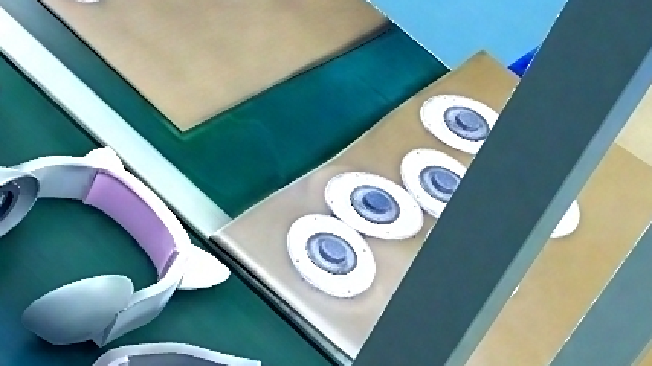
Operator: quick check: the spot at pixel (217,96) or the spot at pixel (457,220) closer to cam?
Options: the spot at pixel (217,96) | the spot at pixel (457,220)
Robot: the spot at pixel (457,220)
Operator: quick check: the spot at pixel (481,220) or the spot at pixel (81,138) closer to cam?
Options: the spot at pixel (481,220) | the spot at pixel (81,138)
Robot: the spot at pixel (481,220)
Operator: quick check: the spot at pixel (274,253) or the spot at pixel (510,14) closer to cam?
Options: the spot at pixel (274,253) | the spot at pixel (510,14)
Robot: the spot at pixel (274,253)
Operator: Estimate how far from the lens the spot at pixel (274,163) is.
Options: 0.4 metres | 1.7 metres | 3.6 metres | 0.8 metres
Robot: 1.7 metres
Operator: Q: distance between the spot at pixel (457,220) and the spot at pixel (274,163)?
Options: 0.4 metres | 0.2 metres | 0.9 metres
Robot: 0.9 metres
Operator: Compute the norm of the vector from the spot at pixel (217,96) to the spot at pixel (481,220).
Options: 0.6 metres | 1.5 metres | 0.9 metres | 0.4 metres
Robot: 0.9 metres
